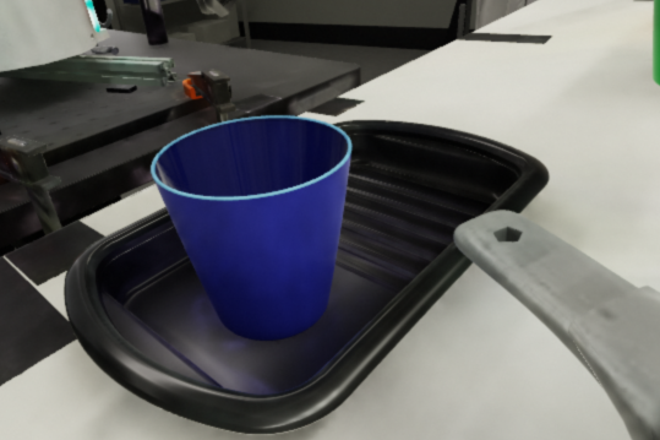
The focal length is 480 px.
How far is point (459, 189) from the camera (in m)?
0.303
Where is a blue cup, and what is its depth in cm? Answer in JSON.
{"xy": [273, 281], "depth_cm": 17.9}
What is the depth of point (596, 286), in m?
0.110
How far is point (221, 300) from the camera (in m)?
0.195
